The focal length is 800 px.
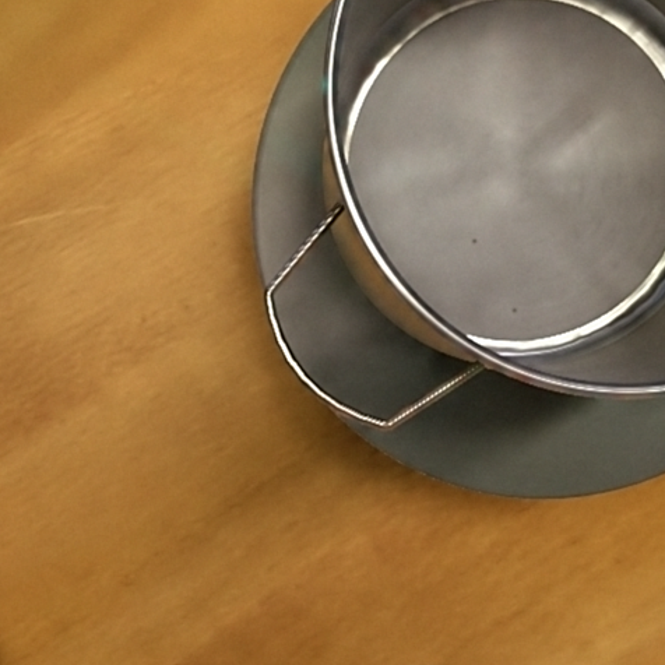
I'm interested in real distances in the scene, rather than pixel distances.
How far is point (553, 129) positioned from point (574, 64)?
0.015 meters

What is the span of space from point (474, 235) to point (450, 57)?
0.135 ft

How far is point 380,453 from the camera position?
0.792 feet

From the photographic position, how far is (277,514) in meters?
0.240

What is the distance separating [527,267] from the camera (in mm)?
194

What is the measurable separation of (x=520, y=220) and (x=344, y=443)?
3.38 inches

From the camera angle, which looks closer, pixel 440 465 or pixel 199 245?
pixel 440 465

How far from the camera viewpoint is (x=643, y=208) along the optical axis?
0.195 metres

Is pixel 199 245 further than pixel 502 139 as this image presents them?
Yes

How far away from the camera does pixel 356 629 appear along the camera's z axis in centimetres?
24.1

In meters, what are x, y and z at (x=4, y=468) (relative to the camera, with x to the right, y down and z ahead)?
(-0.100, 0.041, 0.236)

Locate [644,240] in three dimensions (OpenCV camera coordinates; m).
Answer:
(0.072, -0.021, 0.195)

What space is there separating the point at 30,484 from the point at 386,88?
6.01 inches

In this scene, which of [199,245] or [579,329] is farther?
[199,245]

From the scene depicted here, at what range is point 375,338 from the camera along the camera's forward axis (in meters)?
0.194

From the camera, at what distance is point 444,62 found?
19.3 cm

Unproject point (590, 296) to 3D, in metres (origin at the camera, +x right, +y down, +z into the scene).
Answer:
(0.060, -0.008, 0.195)

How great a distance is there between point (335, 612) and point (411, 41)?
161mm

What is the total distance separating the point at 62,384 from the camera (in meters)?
0.237

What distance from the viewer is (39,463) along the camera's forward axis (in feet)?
0.777

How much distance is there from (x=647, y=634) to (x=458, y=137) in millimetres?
160
